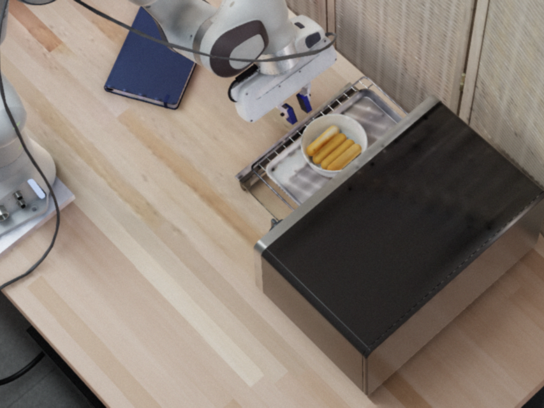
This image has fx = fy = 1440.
The distance between the lens and the boxy machine at (398, 281) is 2.26 m.
The 3D distance between the surface at (428, 373) and the surface at (120, 390) comes to 0.52 m.
The distance between the lens and the surface at (428, 373) is 2.42 m.
The surface at (320, 394) and the surface at (126, 338) sit about 0.35 m from each other.
The distance of the golden-brown rounded stick at (320, 157) from the boxy machine at (398, 281) is about 0.30 m.
The distance separating the surface at (74, 155) and the surface at (119, 304) is roughly 0.32 m.
The camera sees the golden-brown rounded stick at (320, 157) at a depth of 2.46 m.
